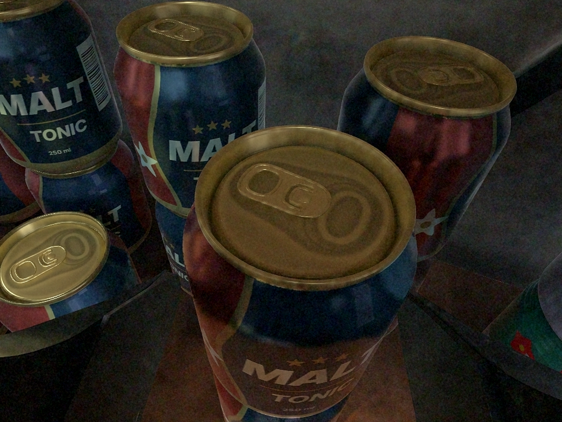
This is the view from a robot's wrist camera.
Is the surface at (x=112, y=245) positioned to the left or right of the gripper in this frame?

left

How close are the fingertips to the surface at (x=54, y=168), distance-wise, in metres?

0.150 m

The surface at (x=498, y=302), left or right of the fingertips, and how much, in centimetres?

15.1 cm right

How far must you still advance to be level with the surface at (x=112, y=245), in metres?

0.036 m

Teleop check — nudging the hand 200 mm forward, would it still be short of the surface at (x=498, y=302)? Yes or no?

no

